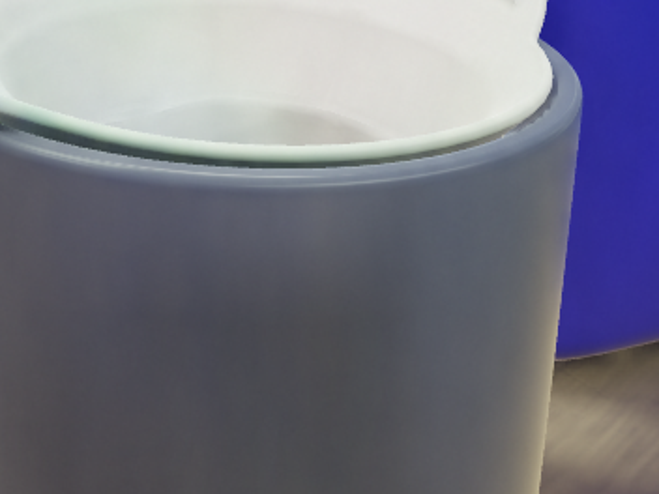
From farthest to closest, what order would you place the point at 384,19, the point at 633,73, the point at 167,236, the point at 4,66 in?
the point at 633,73
the point at 384,19
the point at 4,66
the point at 167,236

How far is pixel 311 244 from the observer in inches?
4.39

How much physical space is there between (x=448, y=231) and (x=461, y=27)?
56mm

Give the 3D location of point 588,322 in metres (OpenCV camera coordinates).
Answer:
(0.052, 0.015, 0.222)

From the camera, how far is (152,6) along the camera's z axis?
0.560 feet

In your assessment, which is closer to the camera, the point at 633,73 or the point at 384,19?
the point at 384,19

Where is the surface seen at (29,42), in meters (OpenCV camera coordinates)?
(-0.040, -0.027, 0.153)

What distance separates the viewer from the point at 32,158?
111mm

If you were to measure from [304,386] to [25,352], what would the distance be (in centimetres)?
3.1

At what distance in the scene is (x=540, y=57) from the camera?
0.15 meters

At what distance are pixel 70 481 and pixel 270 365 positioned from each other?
0.093 feet

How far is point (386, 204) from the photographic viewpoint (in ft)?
0.37

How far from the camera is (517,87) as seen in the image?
142mm

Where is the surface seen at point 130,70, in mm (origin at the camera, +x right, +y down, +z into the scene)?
(-30, -26, 168)

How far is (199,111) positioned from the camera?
17.4 centimetres

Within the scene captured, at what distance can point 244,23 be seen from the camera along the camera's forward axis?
17.6cm

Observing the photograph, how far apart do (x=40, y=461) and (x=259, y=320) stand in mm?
33

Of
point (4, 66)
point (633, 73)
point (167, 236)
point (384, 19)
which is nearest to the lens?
point (167, 236)

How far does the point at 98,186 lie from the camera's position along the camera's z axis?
0.11 metres

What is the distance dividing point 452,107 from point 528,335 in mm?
38

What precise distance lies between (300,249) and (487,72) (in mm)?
54

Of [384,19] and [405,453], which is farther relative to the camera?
[384,19]
